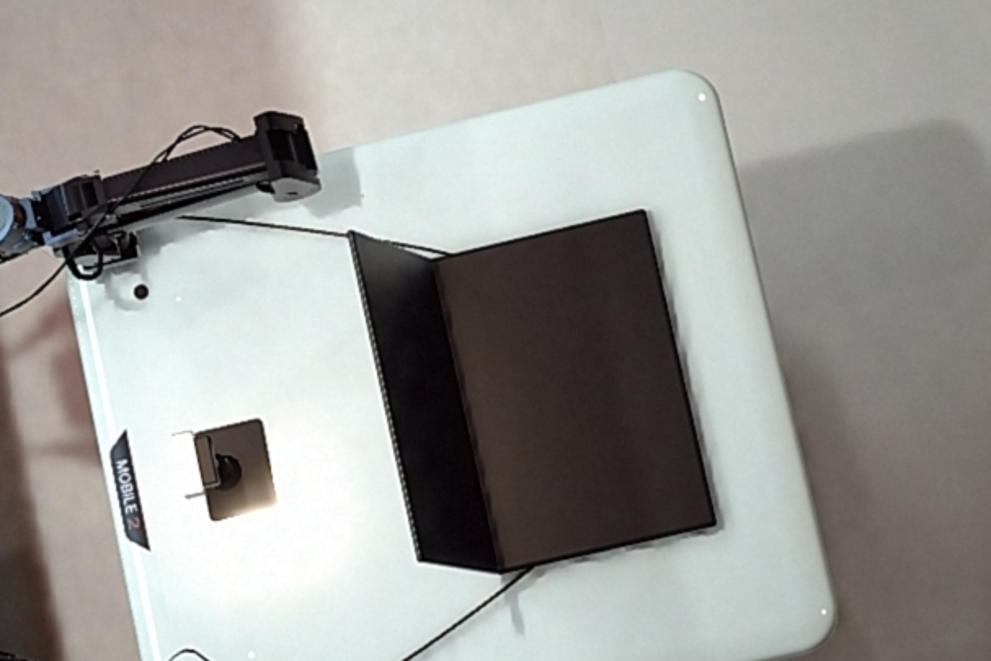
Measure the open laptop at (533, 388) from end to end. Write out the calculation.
True size ≈ 38.0 cm
Edges: (502, 241), (570, 559)
Apparent size = √((570 − 502)² + (559 − 241)²) = 325 px
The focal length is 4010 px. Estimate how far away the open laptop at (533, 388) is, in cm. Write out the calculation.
Depth = focal length × true size ÷ apparent size = 4010 × 38.0 ÷ 325 = 468.9 cm
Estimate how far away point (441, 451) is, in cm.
452.1
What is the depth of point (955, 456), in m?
5.317
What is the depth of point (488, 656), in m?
4.605
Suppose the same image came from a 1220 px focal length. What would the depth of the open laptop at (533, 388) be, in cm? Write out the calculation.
Depth = focal length × true size ÷ apparent size = 1220 × 38.0 ÷ 325 = 142.6 cm
